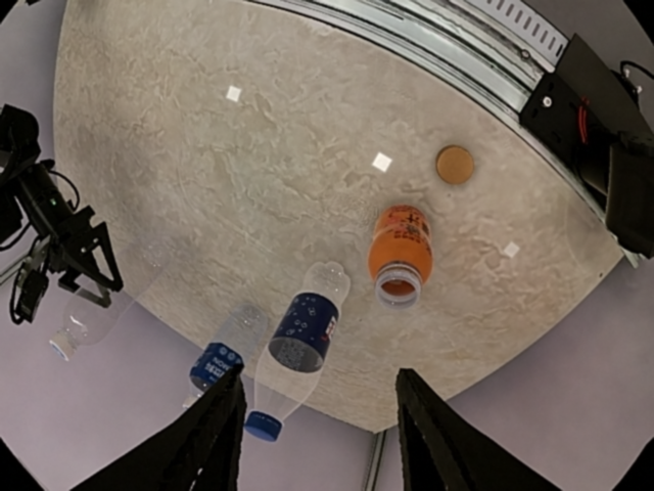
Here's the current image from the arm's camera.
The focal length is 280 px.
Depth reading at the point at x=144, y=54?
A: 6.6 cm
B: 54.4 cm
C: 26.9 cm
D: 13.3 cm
C
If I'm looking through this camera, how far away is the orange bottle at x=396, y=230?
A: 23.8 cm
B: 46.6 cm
A
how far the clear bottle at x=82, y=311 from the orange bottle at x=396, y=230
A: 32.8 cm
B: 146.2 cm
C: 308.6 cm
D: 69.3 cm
A
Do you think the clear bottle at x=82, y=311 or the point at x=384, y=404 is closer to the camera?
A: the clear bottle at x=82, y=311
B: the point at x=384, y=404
A
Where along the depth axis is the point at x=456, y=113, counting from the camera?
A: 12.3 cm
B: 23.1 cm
B
